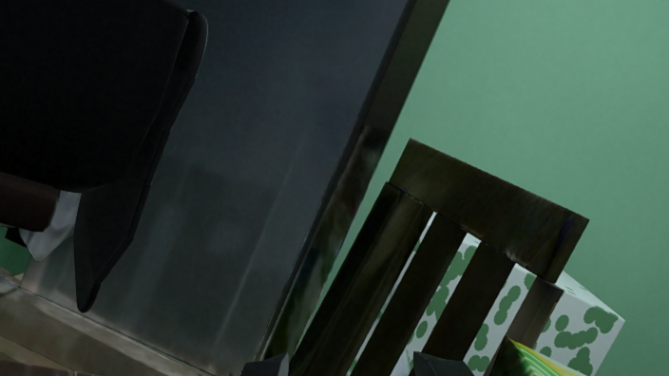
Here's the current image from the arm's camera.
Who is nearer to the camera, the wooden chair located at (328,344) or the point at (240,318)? The wooden chair located at (328,344) is nearer the lens.
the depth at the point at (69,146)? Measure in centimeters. It's roughly 28.9 centimeters from the lens.
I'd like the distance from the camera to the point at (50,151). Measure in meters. 0.287 meters.
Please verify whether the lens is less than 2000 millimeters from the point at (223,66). Yes
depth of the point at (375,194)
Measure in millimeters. 1599 millimeters, roughly.
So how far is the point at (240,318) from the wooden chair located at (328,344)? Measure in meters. Around 0.265 meters, point to point.
